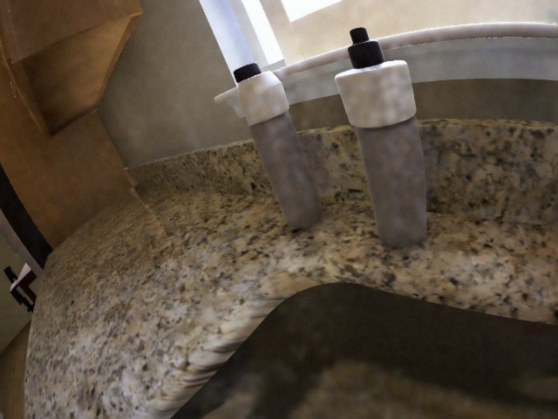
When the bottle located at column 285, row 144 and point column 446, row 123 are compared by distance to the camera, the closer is point column 446, row 123.
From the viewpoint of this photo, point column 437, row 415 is 23 cm away.
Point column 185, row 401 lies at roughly 20 cm from the camera.
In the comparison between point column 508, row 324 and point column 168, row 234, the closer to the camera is point column 508, row 324.
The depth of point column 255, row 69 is 25 cm.
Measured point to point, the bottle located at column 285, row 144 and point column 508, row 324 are 31 cm apart.
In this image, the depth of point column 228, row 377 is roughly 23 cm.
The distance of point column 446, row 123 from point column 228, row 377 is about 35 cm.
